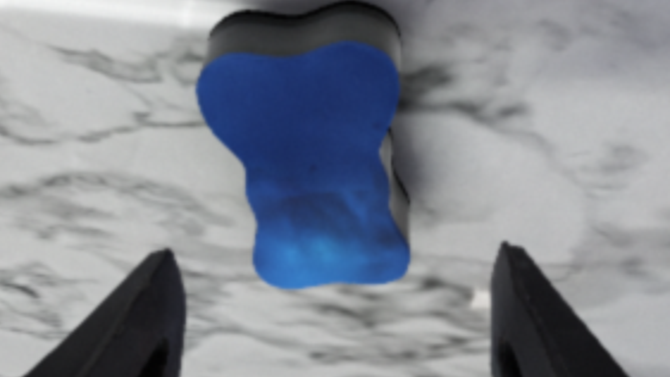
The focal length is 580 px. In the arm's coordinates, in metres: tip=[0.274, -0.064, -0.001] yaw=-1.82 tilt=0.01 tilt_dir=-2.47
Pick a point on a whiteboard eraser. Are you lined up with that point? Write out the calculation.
Whiteboard eraser: at (323, 196)
Going straight down, the gripper lands at: (335, 192)
Offset right in the image ≈ -0.003 m
Offset up in the image ≈ -0.001 m
Image right, in the arm's axes = (cos(yaw), sin(yaw)) = (cos(-1.82), sin(-1.82)) = (-0.247, -0.969)
Image up, in the arm's axes = (-sin(yaw), cos(yaw)) = (0.969, -0.247)
Move = offset right × image right + offset up × image up = -0.003 × (-0.247, -0.969) + (-0.001) × (0.969, -0.247) = (0.000, 0.003) m
Goal = tip + move = (0.274, -0.064) + (0.000, 0.003) = (0.274, -0.061) m
Length of the move = √(0.000² + 0.003²) = 0.003 m
Lined up (within 0.02 m)? 0.003 < 0.02, so yes
